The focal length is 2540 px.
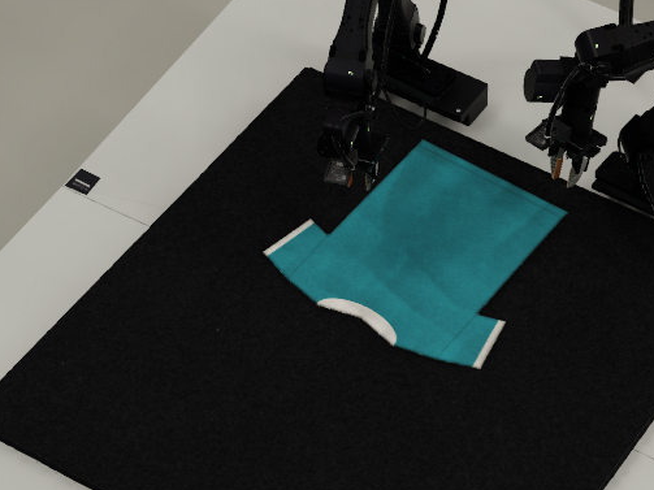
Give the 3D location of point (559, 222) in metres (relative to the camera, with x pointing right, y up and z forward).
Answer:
(0.413, 0.039, 4.506)

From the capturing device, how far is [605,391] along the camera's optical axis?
13.946ft

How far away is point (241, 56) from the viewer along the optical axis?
485.7cm

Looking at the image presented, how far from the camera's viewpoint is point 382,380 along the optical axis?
4293 millimetres

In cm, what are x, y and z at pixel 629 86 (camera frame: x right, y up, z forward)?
(56.7, 29.7, 475.2)

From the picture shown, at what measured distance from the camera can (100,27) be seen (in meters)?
5.972

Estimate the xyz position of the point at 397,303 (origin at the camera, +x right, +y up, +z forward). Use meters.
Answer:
(0.121, -0.101, 4.398)

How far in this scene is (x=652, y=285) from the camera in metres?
4.399

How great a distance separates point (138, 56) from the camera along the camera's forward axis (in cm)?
590.2

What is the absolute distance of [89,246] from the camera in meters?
4.558

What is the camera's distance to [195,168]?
15.323 feet

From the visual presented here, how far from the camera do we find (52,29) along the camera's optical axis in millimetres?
5977

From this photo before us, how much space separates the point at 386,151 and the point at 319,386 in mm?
554
